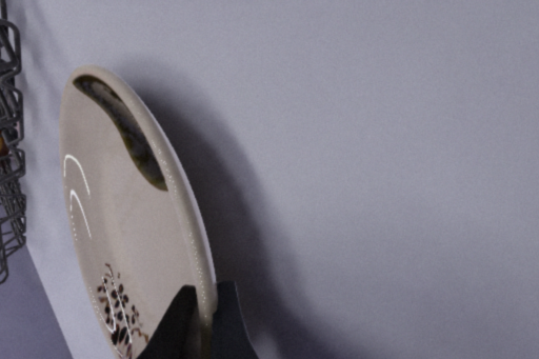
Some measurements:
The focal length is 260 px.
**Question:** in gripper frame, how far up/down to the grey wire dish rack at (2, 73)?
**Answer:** It's 9.5 cm up.

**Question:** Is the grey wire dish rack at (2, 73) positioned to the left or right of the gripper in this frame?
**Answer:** Easy: left.

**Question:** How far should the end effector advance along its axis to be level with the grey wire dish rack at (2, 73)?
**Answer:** Looks like 16.1 cm.

